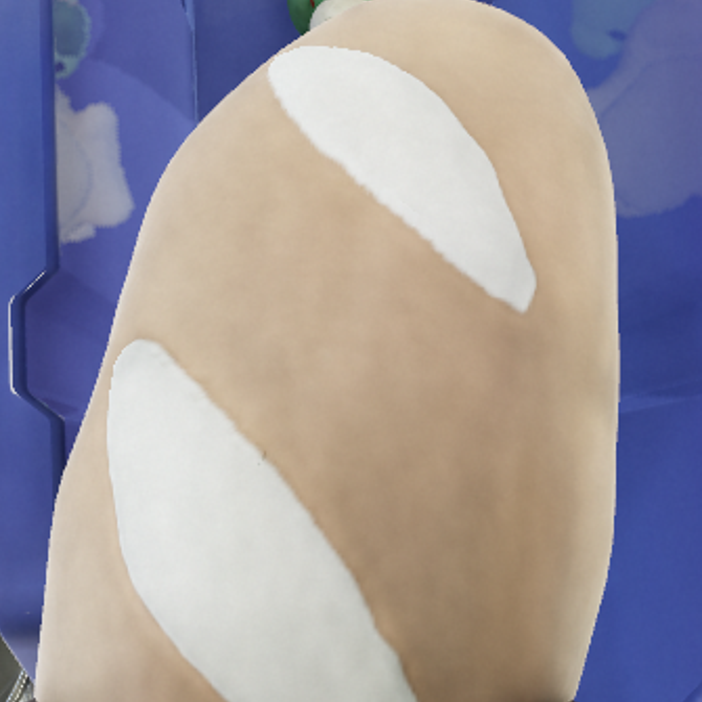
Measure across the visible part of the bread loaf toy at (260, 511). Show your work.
Real size ≈ 5.7 cm
Opposite edges: (69, 460), (600, 602)
Size in the image = √((600 − 69)² + (602 − 460)²) = 550 px
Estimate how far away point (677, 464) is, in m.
0.168
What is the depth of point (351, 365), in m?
0.079
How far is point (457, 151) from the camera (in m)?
0.092
